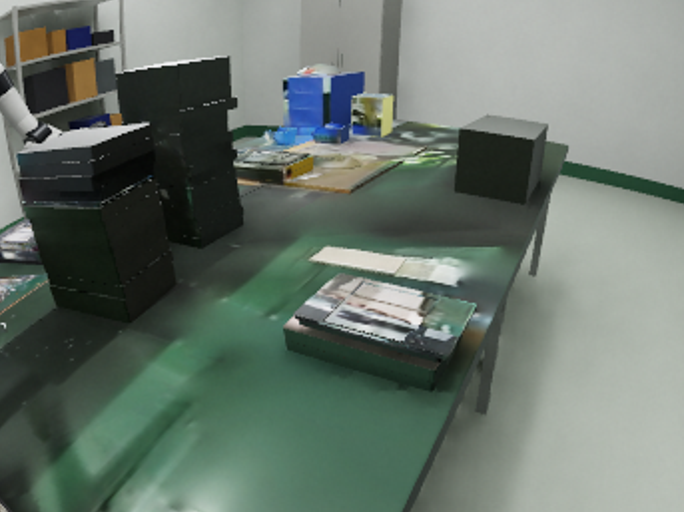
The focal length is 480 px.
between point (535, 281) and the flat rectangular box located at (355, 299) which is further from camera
point (535, 281)

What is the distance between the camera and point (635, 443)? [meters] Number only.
1.35

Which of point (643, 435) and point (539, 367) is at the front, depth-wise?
point (643, 435)

